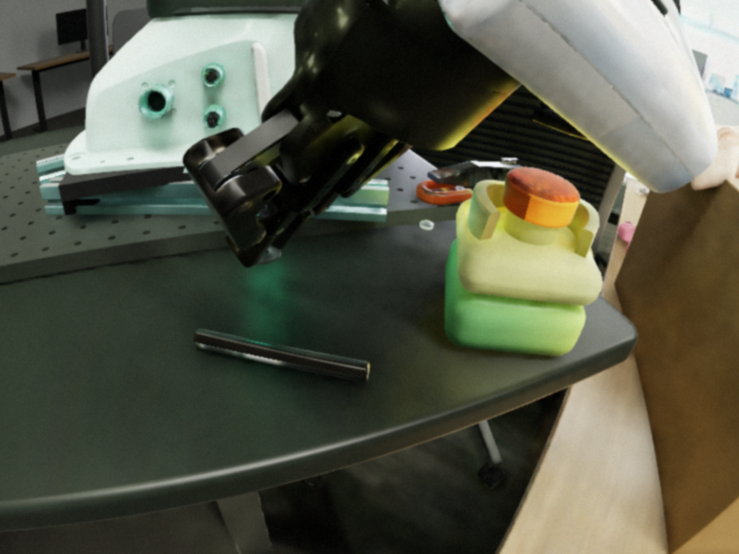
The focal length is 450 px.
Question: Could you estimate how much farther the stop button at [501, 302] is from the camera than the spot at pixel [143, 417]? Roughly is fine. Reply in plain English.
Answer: by 4 centimeters

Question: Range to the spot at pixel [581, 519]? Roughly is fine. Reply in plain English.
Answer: Estimated at 33 centimeters.

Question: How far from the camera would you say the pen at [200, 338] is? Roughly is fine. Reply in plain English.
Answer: Looks like 21 centimeters.

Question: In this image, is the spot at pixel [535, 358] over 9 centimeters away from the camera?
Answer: yes

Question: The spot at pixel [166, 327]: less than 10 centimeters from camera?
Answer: no

